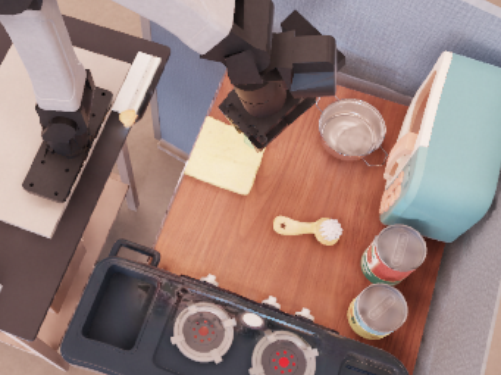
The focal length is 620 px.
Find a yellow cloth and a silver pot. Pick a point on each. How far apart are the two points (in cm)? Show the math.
Yellow cloth: pixel (218, 162), depth ≈ 94.0 cm
Silver pot: pixel (365, 134), depth ≈ 95.8 cm
Offset in the image plane ≈ 23.4 cm
Depth offset = 95.8 - 94.0 = 1.8 cm
Straight-line distance = √(offset in the image plane² + depth offset²) = √(23.4² + 1.8²) = 23.5 cm
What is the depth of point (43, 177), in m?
0.923
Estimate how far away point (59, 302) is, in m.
1.403
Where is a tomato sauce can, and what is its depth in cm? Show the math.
Position in the image: (375, 271)
Edge pixels: (361, 256), (400, 281)
Span in the image = √((400 - 361)² + (281 - 256)²) = 46 px
True span ≈ 6.4 cm
Depth = focal length · true span / span in the image = 620 · 6.4 / 46 = 86.3 cm
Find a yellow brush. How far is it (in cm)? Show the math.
Position in the image: (328, 237)
Edge pixels: (273, 220), (340, 234)
Span in the image = √((340 - 273)² + (234 - 220)²) = 68 px
True span ≈ 9.8 cm
Depth = focal length · true span / span in the image = 620 · 9.8 / 68 = 89.4 cm
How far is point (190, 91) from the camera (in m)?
1.429
